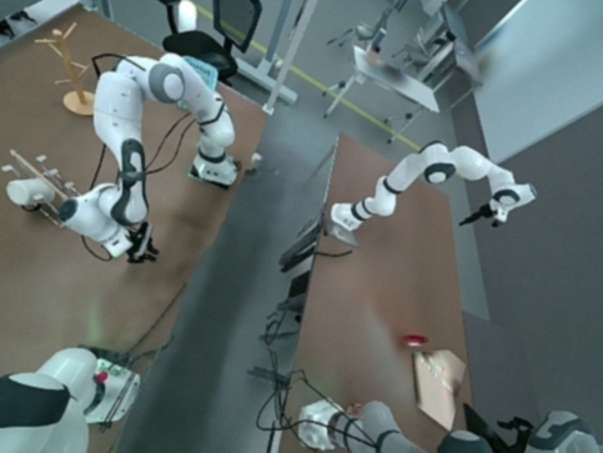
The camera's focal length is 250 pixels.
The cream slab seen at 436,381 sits 57.1 in from the camera.
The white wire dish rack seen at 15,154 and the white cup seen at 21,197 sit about 6.1 in from each other.
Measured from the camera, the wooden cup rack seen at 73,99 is 47.1 in away.
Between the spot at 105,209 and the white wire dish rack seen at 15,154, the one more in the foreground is the spot at 105,209.
